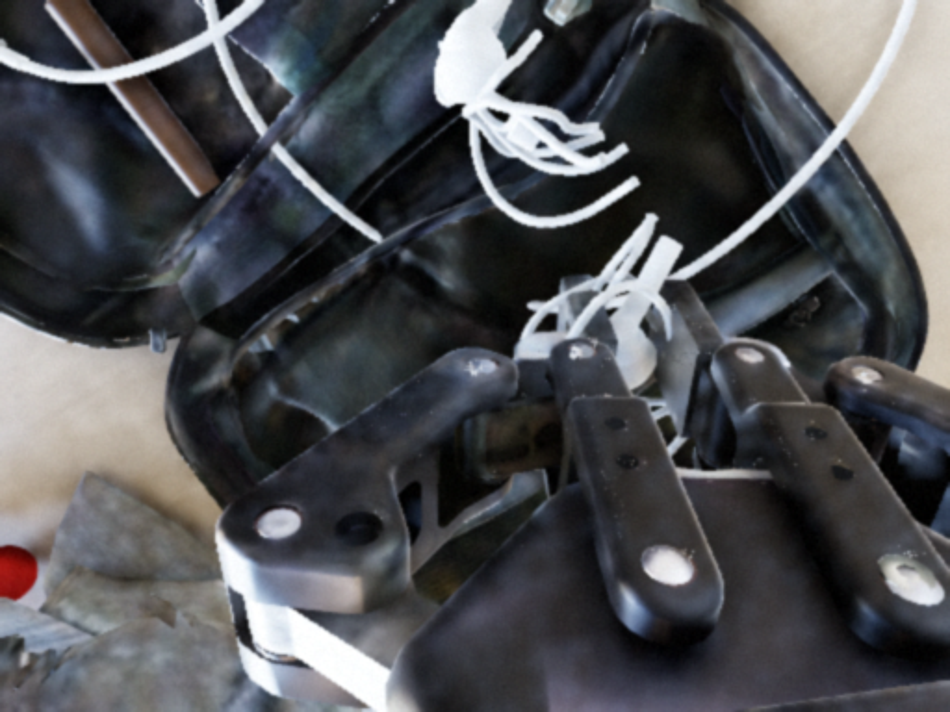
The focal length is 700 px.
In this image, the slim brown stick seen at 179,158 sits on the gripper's left.
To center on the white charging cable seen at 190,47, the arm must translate left.
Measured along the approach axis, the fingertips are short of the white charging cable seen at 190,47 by 36 millimeters.
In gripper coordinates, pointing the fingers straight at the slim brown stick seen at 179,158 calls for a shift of 122 millimeters to the left and 26 millimeters up.
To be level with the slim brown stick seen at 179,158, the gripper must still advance 47 millimeters.
